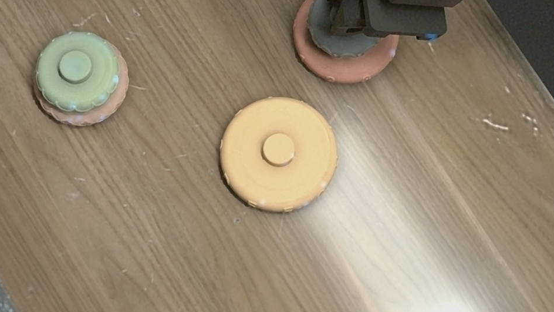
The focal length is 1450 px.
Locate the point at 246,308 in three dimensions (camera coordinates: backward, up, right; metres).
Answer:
(-1.134, -0.120, -0.024)

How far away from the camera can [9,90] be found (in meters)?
1.179

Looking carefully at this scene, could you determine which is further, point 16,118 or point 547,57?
point 547,57

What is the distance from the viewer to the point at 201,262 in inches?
45.01

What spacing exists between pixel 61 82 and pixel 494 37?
1.165ft

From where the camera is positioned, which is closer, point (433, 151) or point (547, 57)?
point (433, 151)

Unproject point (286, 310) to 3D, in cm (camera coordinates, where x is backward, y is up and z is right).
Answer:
(-113.4, -12.1, 0.8)

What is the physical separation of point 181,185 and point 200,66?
0.334ft

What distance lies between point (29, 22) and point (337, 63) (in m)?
0.257

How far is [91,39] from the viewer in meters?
1.154

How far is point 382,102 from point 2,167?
312mm

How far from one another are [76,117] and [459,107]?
310 millimetres

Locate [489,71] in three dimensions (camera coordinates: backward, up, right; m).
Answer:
(-1.185, 0.069, 0.174)

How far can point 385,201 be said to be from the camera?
1156mm

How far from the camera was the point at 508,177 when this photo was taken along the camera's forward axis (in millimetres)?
1162

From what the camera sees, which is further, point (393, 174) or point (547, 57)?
point (547, 57)

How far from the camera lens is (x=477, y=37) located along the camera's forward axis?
3.911ft

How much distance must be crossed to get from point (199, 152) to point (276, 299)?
0.442 ft

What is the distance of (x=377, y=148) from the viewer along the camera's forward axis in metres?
1.168

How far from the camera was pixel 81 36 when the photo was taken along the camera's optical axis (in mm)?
1155

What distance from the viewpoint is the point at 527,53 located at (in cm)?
184.6
